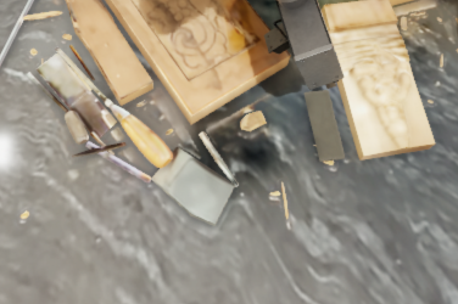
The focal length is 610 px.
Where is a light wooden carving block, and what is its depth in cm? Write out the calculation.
Pixel: (394, 128)
Endpoints: (353, 1), (398, 154)
Apparent size = sqrt((398 - 353)^2 + (154 - 1)^2) = 159 px
Actual size ≈ 23.4 cm
Depth = focal length * actual size / apparent size = 610 * 23.4 / 159 = 89.8 cm
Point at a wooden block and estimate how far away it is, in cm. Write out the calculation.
Pixel: (84, 18)
Endpoints: (81, 41), (114, 21)
Apparent size = sqrt((114 - 81)^2 + (41 - 21)^2) = 39 px
Actual size ≈ 5.6 cm
Depth = focal length * actual size / apparent size = 610 * 5.6 / 39 = 87.6 cm
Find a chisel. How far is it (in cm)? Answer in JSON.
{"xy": [158, 150], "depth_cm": 80.6}
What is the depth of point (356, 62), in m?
0.862
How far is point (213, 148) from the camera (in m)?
0.833
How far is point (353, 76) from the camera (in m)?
0.856
